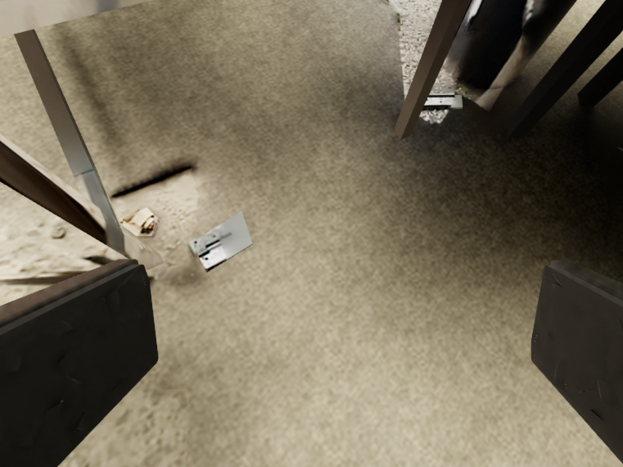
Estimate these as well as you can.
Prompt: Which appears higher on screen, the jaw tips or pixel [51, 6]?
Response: pixel [51, 6]

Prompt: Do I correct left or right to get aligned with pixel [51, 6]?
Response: left

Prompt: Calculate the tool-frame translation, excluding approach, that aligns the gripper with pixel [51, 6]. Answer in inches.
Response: 8.6 in left, then 5.6 in up

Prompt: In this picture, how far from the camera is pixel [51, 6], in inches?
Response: 10.0 in

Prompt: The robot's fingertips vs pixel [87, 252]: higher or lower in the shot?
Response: lower

